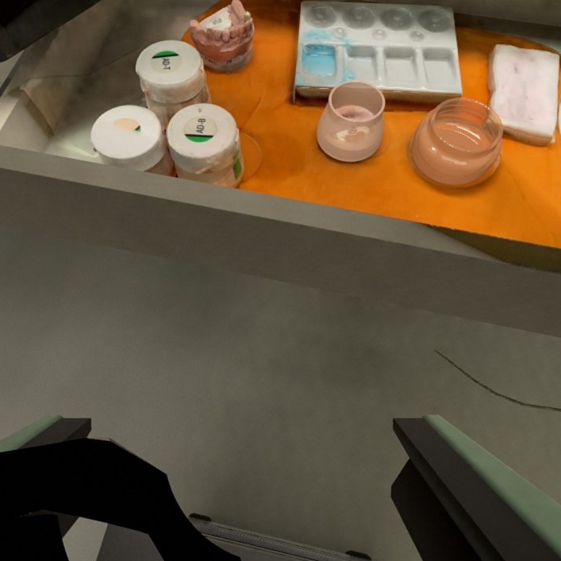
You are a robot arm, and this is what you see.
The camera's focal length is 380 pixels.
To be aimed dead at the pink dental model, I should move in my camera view up.
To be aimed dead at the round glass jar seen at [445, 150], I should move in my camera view up.
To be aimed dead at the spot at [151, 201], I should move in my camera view up.
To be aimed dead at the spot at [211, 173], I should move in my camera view up.
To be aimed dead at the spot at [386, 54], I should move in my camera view up.
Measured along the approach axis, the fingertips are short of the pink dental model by 30.3 centimetres.
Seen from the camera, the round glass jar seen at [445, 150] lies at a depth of 32.9 centimetres.
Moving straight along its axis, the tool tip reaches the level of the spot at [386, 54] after 31.3 centimetres.
